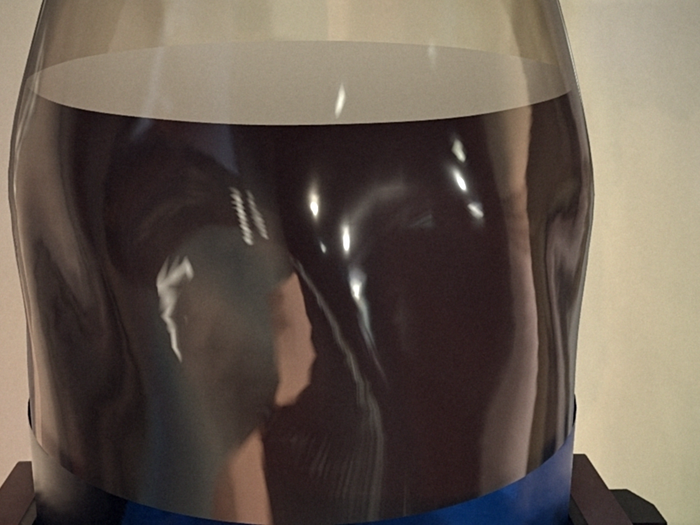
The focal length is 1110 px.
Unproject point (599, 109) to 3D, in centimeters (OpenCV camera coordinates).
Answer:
(5.4, -3.3, 24.2)

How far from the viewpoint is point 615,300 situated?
0.246m

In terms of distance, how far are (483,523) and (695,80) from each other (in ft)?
0.431

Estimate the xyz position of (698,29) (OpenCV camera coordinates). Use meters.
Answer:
(0.066, -0.044, 0.211)

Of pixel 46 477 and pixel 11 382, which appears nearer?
pixel 46 477

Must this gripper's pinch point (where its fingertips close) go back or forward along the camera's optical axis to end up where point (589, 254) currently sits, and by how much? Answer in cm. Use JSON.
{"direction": "forward", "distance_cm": 10.3}

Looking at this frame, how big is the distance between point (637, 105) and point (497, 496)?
0.140m

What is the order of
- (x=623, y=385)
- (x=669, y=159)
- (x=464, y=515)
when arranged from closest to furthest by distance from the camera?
(x=464, y=515)
(x=669, y=159)
(x=623, y=385)

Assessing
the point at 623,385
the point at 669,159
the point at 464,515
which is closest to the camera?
the point at 464,515

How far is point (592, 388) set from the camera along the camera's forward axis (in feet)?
0.850

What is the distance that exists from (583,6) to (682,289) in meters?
0.065

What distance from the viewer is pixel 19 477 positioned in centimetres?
14.0

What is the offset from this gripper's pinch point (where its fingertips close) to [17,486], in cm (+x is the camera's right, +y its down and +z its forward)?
(-3.5, -0.8, -1.4)

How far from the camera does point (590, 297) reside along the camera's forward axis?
25.5 cm

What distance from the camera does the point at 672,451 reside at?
23.5cm

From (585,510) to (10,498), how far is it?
69mm

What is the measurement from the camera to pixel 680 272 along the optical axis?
0.225m

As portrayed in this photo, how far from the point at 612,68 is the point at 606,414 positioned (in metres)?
0.078

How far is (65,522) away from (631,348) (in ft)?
0.518

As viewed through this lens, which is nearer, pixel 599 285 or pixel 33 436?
pixel 33 436

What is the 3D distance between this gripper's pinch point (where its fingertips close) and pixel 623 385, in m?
0.118

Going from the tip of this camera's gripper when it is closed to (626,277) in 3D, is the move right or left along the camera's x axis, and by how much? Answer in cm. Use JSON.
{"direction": "right", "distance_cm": 6.6}

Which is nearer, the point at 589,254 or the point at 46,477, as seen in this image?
the point at 46,477

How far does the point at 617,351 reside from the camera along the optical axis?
0.248m

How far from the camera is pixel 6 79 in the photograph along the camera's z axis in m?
0.231

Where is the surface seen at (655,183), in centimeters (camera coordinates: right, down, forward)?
(6.2, -1.6, 22.8)

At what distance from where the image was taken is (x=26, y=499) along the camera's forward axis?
0.133 m
